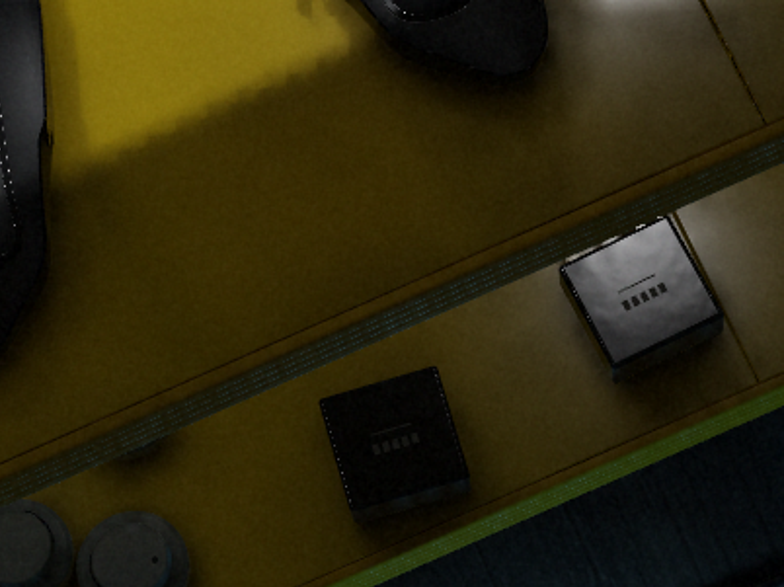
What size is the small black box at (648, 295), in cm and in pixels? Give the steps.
True size ≈ 11.1 cm
Endpoints: (583, 328), (700, 270)
Size in the image = √((700 - 583)² + (328 - 270)²) = 131 px
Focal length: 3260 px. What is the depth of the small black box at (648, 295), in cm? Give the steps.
Depth = focal length × true size / size in the image = 3260 × 11.1 / 131 = 276.2 cm
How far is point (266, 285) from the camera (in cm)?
230.8
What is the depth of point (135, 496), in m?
2.847
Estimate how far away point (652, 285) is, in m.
2.785
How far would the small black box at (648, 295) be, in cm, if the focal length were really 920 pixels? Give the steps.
Depth = focal length × true size / size in the image = 920 × 11.1 / 131 = 78.0 cm
